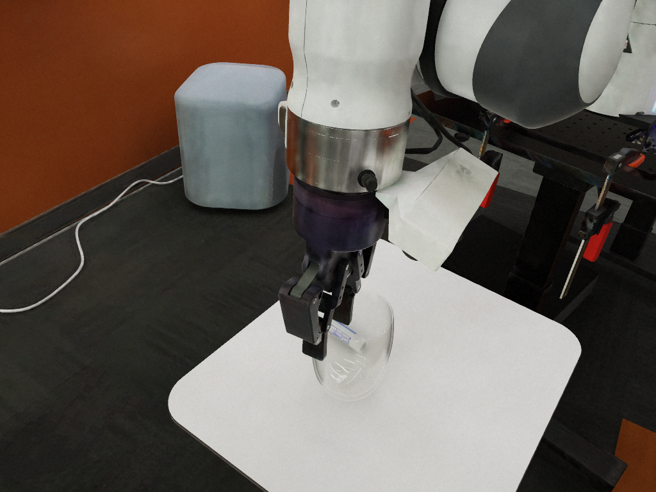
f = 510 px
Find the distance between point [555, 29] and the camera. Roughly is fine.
0.3 metres
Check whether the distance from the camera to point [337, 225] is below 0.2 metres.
nope
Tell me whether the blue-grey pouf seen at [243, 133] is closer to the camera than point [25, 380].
nope
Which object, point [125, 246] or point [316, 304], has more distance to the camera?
point [125, 246]
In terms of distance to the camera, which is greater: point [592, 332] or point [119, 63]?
point [119, 63]
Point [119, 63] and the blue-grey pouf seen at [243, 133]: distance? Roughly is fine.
0.5 metres
